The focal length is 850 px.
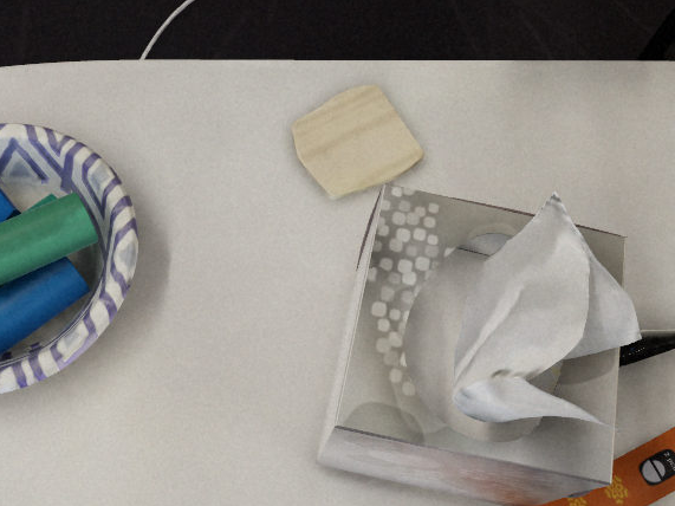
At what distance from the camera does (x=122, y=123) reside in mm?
517

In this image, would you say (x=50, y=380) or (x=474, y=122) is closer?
(x=50, y=380)

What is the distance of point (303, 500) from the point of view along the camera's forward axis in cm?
45.3

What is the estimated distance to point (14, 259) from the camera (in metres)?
0.428

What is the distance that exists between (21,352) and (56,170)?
101 mm

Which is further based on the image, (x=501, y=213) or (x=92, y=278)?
(x=92, y=278)

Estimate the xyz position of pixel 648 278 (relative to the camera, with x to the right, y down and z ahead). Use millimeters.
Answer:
(188, 15, 510)

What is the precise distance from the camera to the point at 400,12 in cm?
146.0

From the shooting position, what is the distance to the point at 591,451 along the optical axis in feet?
1.119

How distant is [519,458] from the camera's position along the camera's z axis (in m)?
0.338

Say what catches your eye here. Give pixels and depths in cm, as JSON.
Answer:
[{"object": "blue cylinder", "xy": [19, 312], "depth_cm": 44.2}, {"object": "grey tissue box", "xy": [537, 305], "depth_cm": 31.5}]

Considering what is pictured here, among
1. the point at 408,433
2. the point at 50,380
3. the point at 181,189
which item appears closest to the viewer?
the point at 408,433

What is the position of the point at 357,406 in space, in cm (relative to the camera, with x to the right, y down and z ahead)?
(0.8, 6.0, 33.9)

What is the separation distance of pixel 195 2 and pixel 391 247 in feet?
3.878

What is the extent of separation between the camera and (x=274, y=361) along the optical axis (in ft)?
1.561

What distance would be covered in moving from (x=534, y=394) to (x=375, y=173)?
9.19 inches

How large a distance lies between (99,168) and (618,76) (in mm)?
342

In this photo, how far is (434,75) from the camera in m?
0.547
